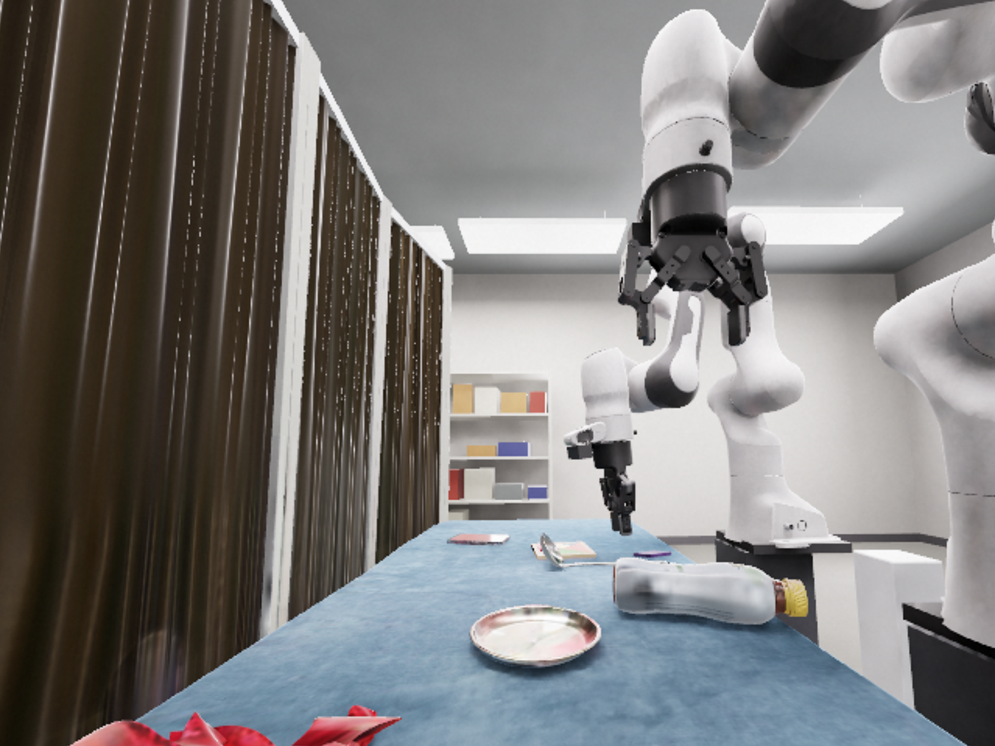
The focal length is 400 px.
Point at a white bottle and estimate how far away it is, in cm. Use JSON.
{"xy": [727, 600], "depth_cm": 44.5}
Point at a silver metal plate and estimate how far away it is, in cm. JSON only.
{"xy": [564, 628], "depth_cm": 44.9}
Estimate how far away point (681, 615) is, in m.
0.48
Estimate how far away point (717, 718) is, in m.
0.29
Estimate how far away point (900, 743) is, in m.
0.27
